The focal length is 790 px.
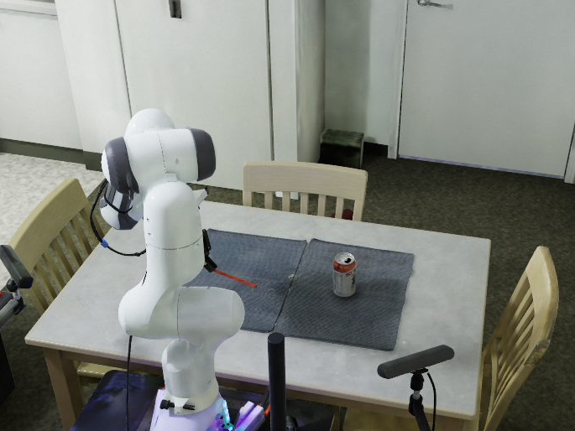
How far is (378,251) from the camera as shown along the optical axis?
2.455m

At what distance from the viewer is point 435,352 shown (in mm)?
1648

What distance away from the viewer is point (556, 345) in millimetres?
3153

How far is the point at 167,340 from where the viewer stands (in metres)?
2.149

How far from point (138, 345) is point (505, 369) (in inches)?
40.77

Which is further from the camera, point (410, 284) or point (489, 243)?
point (489, 243)

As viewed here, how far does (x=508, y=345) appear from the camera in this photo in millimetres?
2280

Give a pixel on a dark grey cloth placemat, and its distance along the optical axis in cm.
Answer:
(364,308), 223.1 cm

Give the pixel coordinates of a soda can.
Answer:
[343, 278]

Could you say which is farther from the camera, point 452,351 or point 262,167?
point 262,167

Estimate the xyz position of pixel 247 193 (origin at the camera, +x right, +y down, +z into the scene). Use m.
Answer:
(-0.136, -0.076, 2.702)

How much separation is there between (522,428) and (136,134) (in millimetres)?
1940

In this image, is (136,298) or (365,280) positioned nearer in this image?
(136,298)

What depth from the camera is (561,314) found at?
3.312 meters

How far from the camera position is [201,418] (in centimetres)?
173.3

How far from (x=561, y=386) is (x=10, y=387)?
207.2 cm

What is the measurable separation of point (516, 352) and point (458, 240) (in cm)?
44.1

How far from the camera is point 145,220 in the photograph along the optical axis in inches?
59.51

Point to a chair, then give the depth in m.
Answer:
(344,177), 2.634 m

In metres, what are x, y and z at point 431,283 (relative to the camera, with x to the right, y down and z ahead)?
(0.428, 0.203, 2.321)
